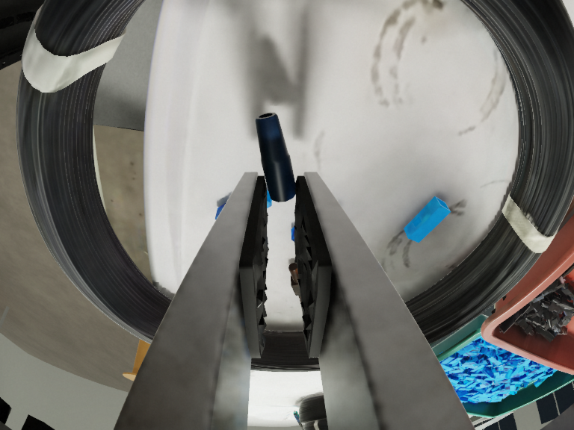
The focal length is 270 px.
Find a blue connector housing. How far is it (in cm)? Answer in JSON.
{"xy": [427, 213], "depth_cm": 12.6}
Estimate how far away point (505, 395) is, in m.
0.309
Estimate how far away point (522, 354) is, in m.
0.190
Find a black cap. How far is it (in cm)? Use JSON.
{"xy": [267, 140], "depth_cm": 6.5}
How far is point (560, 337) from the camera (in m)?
0.197
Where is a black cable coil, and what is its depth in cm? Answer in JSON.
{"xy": [62, 111], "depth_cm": 5.8}
